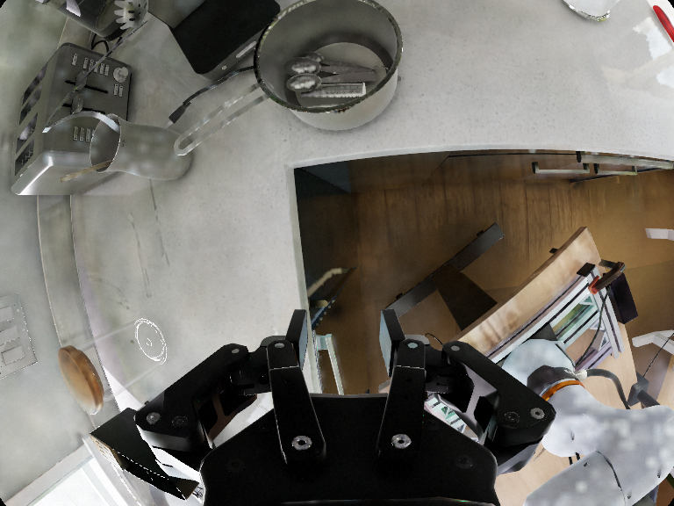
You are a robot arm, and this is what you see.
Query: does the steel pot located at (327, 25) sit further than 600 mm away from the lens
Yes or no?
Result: No.
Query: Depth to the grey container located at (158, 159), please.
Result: 347 mm.
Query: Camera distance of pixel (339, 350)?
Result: 669 mm.
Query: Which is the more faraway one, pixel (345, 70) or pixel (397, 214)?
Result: Pixel (397, 214).
